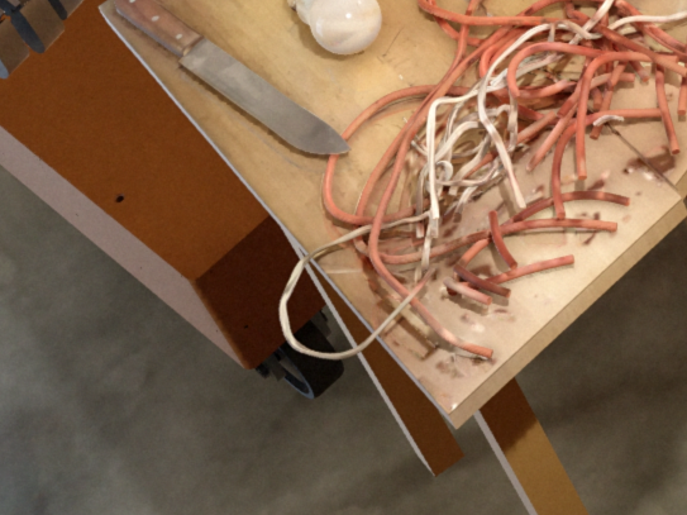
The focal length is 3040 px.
depth of the orange cables located at (x=601, y=60) (metres):
2.38
the white cord located at (x=429, y=167) distance from lens (metres):
2.34
depth of the large knife located at (x=177, y=34) (metres):
2.63
